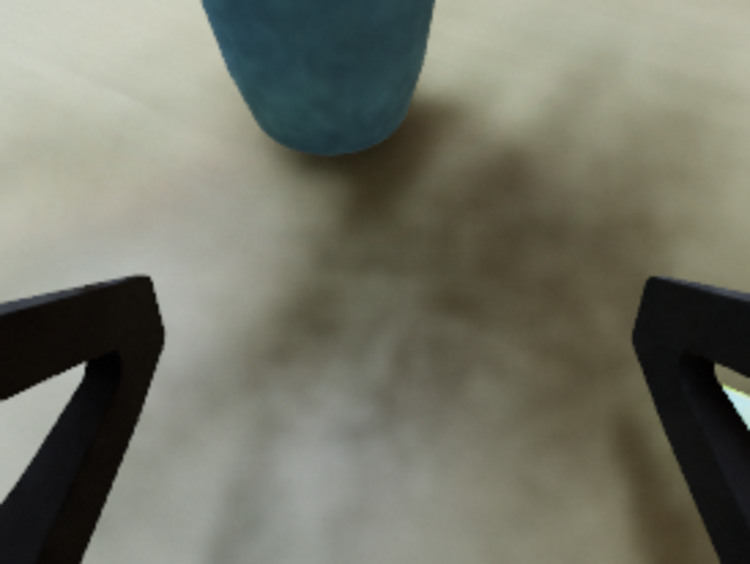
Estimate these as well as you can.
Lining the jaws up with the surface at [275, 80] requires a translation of 3.8 cm to the left and 2.7 cm up.
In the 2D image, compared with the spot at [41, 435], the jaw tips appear higher.
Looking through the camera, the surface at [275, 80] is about 15.9 cm away.
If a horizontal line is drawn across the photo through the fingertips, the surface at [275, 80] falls above it.
